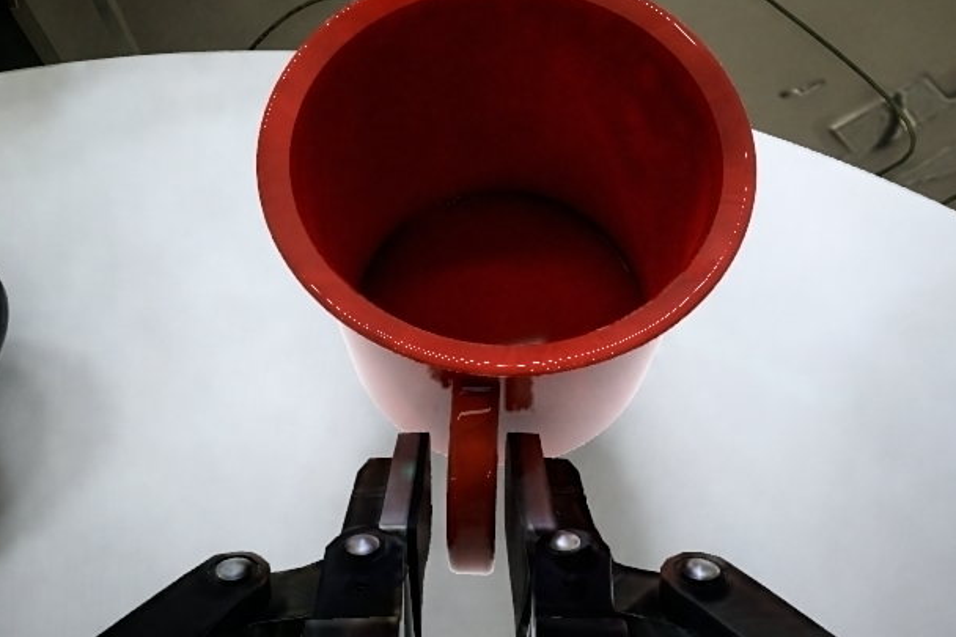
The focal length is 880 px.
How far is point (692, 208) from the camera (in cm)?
18.1
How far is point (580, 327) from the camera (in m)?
0.230
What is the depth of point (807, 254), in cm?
29.8
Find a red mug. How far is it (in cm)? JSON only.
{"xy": [576, 145], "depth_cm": 22.3}
